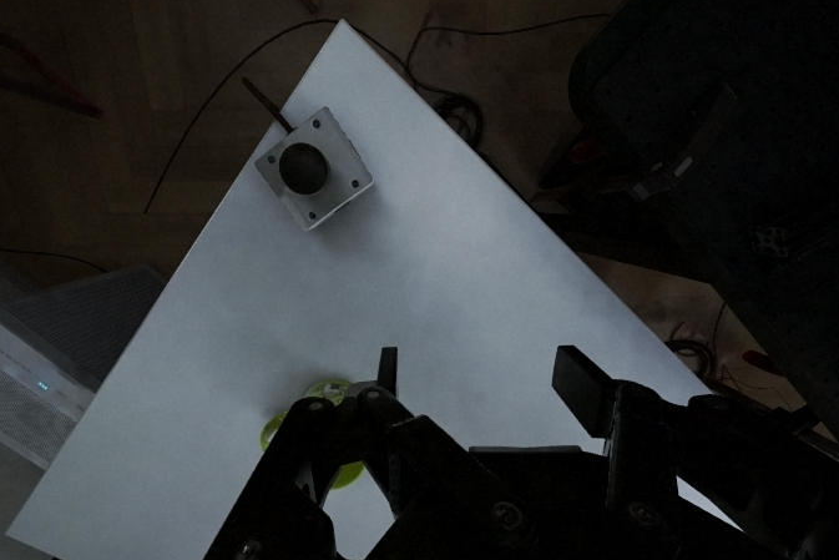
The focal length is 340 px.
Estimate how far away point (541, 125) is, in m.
0.992
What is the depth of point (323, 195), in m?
0.309
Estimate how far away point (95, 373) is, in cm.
71.2
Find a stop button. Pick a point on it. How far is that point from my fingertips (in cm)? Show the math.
Where the fingertips would meet: pixel (473, 358), depth ≈ 16.5 cm
Stop button: pixel (328, 168), depth ≈ 26.7 cm
Ahead = object depth - fingertip depth = 26.7 - 16.5 = 10.2 cm
Right of the fingertips ≈ -8.7 cm
Down from the fingertips ≈ -13.6 cm
Distance = sqrt(ahead^2 + right^2 + down^2) = sqrt(10.2^2 + (-8.7)^2 + (-13.6)^2) = 19.1 cm
